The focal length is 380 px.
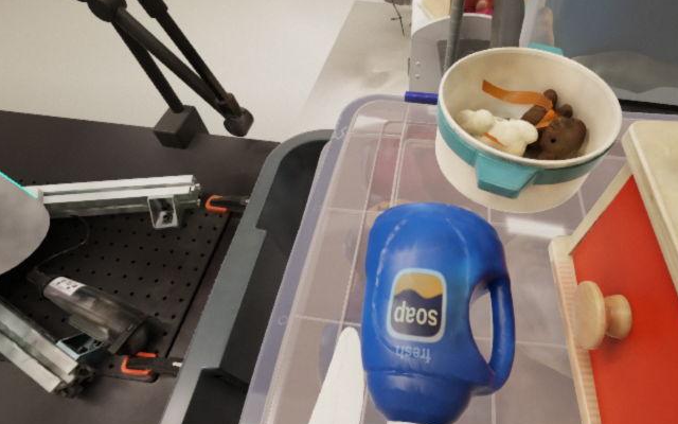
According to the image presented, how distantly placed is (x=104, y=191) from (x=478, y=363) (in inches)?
28.01

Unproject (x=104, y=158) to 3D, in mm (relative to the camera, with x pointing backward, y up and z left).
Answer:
(-814, 95, 425)

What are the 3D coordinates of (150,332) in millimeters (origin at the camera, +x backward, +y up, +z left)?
(-557, -166, 244)

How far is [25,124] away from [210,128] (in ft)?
3.542

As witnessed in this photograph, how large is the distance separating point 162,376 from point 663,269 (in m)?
0.581

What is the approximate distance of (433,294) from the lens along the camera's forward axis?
0.534 ft

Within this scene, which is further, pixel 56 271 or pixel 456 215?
pixel 56 271

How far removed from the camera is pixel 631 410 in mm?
146

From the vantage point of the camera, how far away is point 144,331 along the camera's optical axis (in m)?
0.547

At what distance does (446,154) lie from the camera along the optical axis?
26.8cm

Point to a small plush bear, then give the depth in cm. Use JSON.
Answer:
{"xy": [553, 146], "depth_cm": 26.9}

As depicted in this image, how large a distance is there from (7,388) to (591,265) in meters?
0.709

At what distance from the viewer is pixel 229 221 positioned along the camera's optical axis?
686 mm

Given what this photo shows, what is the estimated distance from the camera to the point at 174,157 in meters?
0.794

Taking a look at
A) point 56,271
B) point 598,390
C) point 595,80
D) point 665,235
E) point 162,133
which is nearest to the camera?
point 665,235

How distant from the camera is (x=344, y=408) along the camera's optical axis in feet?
0.662

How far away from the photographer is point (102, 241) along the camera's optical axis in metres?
0.687

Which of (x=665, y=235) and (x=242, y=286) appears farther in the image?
(x=242, y=286)
